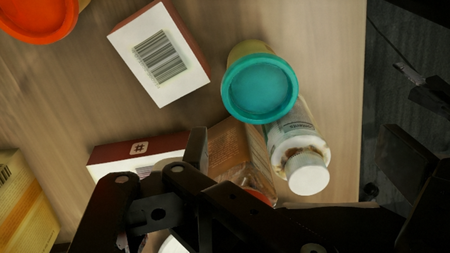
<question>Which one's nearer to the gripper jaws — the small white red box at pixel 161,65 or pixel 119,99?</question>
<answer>small white red box at pixel 161,65</answer>
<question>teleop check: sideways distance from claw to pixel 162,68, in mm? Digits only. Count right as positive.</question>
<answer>-79</answer>
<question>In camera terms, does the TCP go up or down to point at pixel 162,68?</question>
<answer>up</answer>
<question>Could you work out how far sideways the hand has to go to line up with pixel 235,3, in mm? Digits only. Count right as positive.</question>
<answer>-26</answer>
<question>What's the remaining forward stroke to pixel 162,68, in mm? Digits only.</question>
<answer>71</answer>
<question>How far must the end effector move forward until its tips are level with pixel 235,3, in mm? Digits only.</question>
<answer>95</answer>
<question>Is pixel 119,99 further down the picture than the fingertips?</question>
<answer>no</answer>
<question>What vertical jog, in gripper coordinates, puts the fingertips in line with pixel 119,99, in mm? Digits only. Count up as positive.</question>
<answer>-18</answer>
